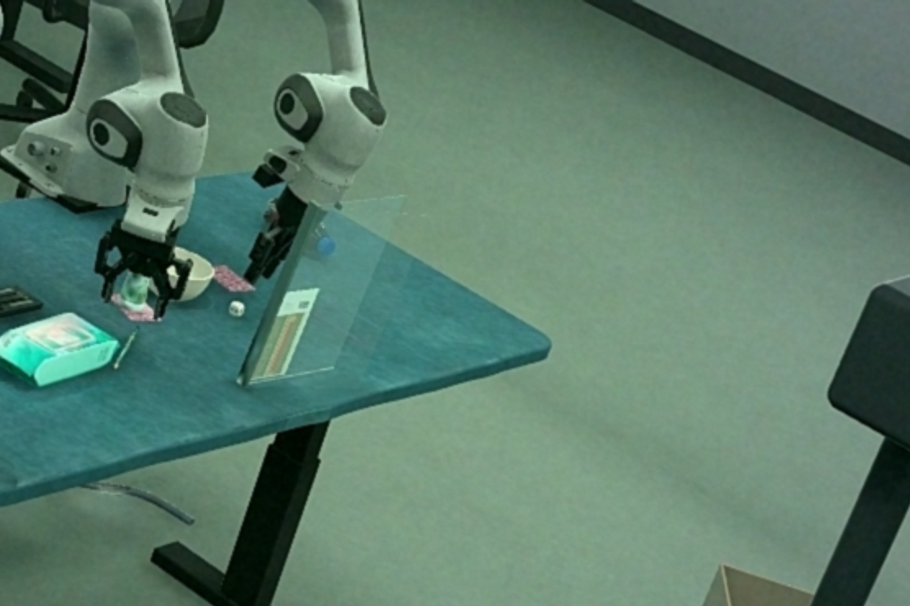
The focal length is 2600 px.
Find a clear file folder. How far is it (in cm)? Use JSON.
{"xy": [328, 266], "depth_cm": 374.6}
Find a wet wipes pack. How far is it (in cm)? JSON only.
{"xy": [85, 346], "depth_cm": 365.9}
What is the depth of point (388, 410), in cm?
569.6
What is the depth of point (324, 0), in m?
3.952
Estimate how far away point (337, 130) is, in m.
3.851
